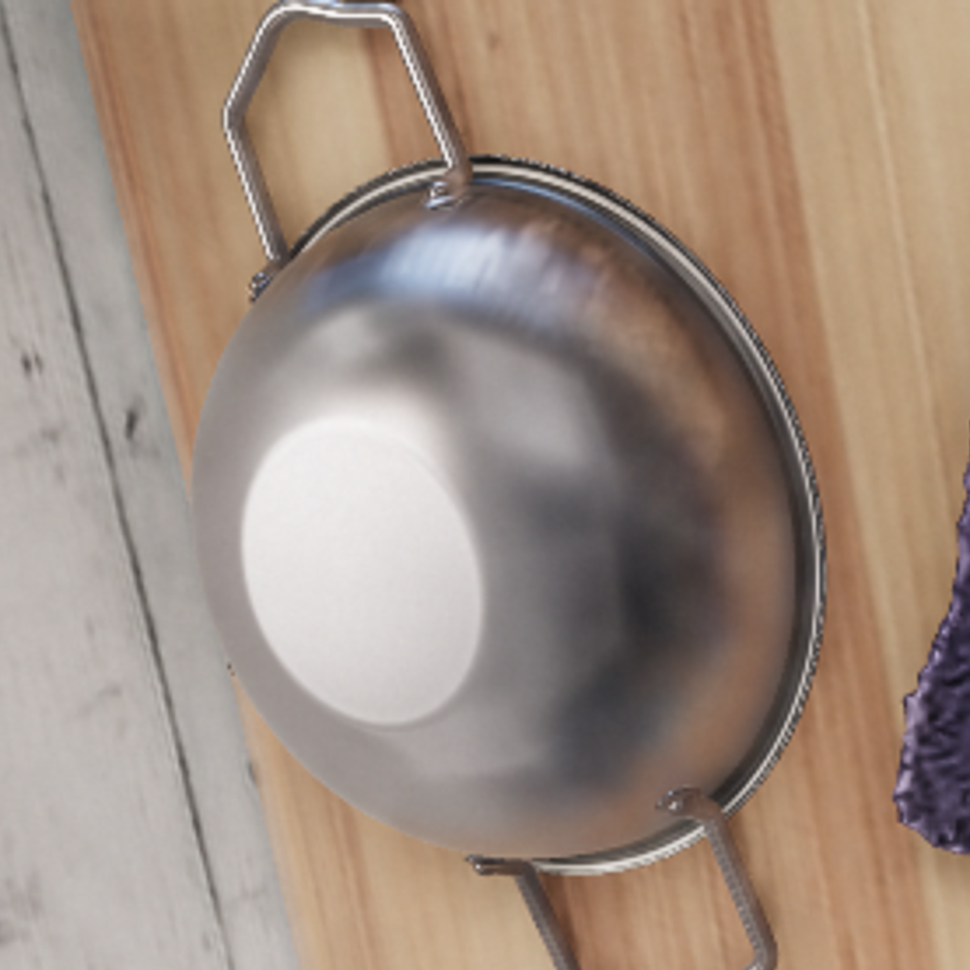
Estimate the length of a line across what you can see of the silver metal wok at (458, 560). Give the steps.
Real span ≈ 8.3 cm
Edge pixels: (290, 754), (710, 272)
Apparent span = sqrt((710 - 290)^2 + (754 - 272)^2) = 639 px
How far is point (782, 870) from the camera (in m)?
0.291
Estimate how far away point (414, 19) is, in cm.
28.6
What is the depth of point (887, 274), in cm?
26.1
